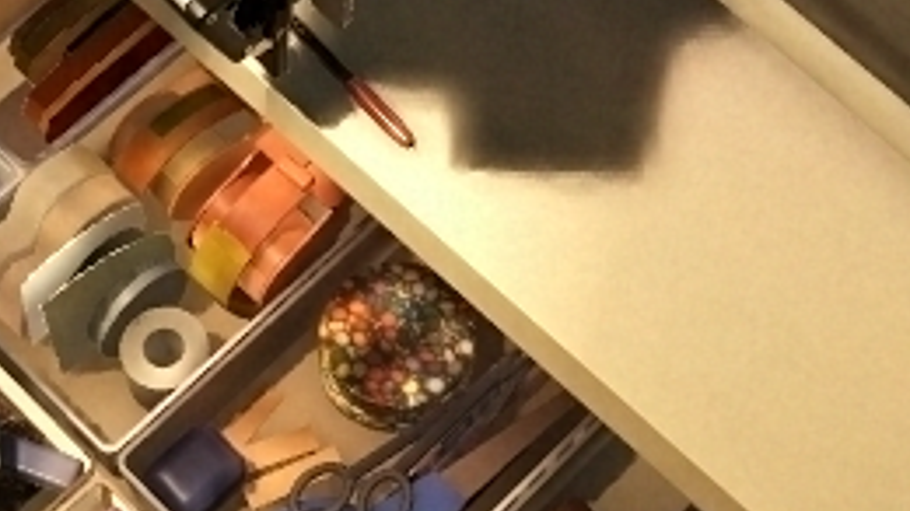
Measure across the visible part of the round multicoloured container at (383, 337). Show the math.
Physical span ≈ 8.0 cm
Edge pixels: (319, 348), (475, 348)
Span in the image = 475 - 319 = 156 px
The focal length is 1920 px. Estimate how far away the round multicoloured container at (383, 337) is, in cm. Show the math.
Distance from the camera = focal length · physical span / span in the image = 1920 · 8.0 / 156 = 98.5 cm
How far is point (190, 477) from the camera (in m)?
0.968
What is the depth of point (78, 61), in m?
1.052
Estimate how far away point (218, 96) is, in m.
1.040
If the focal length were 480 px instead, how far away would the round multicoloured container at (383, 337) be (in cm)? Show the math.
Distance from the camera = focal length · physical span / span in the image = 480 · 8.0 / 156 = 24.6 cm
